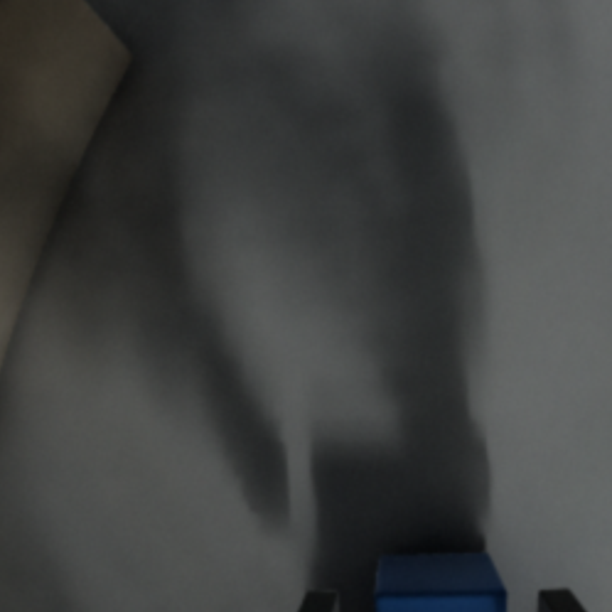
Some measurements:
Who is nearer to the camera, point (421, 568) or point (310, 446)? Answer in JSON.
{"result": "point (421, 568)"}
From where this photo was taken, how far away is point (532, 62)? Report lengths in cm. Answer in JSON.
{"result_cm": 15.5}
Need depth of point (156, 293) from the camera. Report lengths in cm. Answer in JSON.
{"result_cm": 16.4}
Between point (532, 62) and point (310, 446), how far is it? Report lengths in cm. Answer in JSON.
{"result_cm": 12.3}
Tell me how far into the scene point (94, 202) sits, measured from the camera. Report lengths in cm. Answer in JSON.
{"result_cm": 17.0}
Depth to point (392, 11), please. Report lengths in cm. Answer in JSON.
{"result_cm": 16.2}
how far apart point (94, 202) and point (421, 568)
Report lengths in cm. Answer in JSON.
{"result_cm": 13.5}
